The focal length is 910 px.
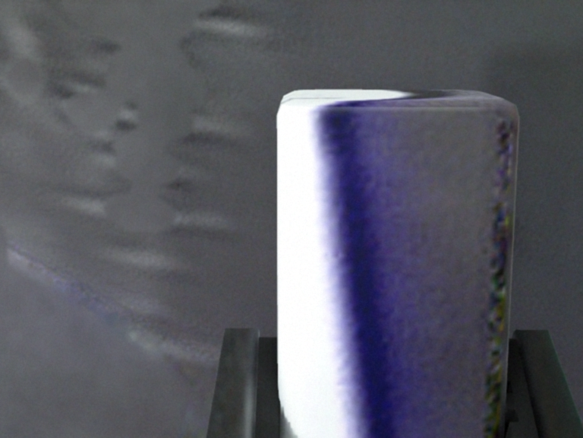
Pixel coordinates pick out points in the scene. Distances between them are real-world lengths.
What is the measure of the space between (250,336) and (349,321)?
0.057 feet

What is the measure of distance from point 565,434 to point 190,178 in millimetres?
102

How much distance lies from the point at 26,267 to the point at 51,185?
19 millimetres

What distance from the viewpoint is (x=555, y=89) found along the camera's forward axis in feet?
0.60

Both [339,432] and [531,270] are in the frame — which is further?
[531,270]

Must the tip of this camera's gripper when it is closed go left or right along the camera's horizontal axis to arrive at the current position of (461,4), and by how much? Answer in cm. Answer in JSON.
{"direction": "right", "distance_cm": 2.1}

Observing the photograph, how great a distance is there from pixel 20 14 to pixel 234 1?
4.3 centimetres

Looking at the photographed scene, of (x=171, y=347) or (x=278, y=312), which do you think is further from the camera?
(x=171, y=347)

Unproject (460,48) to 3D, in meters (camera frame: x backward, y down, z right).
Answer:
(-0.182, -0.034, 0.034)

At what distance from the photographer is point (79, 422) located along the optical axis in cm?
19.9

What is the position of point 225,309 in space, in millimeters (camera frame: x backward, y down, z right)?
(-193, 19, -14)

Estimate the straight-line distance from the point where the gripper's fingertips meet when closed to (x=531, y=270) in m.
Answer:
0.08

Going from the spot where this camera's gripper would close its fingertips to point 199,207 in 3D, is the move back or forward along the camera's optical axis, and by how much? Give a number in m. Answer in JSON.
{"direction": "forward", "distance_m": 0.063}

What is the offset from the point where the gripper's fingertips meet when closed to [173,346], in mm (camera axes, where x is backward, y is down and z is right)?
(-70, 4, -38)

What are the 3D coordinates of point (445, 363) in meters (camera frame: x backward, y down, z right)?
(-0.107, 0.017, 0.018)

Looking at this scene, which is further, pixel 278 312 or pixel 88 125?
pixel 88 125

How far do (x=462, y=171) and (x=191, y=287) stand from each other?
0.10m

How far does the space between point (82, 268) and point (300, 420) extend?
3.72 inches

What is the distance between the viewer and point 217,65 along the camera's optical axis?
0.599 ft

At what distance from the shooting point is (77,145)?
0.19m

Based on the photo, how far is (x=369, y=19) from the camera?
0.18 meters

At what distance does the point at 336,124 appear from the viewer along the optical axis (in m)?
0.10

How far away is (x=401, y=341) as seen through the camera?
0.11 metres

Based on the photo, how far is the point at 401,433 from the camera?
0.358 feet

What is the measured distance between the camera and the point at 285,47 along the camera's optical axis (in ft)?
0.60
